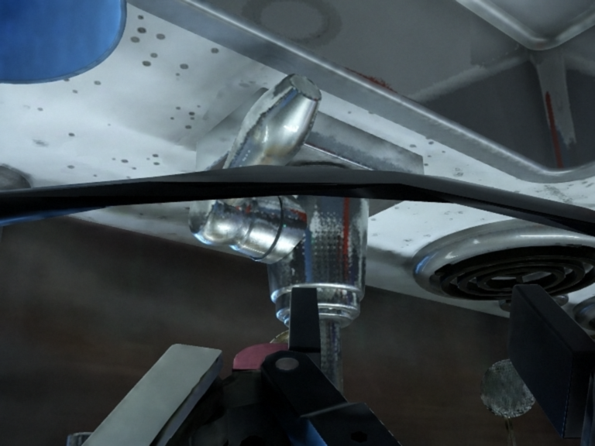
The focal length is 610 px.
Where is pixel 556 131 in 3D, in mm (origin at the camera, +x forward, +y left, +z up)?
(297, -125, 44)

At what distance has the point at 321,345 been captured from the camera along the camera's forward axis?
9.04 inches

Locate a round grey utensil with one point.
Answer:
[512, 390]

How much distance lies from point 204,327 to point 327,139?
0.170 m

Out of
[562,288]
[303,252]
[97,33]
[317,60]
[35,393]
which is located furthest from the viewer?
[562,288]

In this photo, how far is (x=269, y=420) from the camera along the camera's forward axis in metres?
0.118

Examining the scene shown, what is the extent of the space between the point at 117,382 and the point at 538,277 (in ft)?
0.938

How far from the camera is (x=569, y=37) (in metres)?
0.301

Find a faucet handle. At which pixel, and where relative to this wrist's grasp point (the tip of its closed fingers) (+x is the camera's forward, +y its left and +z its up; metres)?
[267,124], offset (0.028, 0.041, 0.054)

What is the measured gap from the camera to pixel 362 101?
0.235 m

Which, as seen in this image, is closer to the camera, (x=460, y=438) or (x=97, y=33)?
(x=97, y=33)

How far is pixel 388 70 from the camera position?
9.19 inches

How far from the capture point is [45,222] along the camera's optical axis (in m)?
0.326

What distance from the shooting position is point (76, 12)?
116 mm

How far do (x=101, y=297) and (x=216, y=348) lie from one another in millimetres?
75

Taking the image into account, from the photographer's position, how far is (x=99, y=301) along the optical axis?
0.331 metres

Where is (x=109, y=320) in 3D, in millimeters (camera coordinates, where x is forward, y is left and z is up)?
(331, 101, -52)

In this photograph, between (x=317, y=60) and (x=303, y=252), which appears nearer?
(x=317, y=60)

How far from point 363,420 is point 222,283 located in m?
0.296
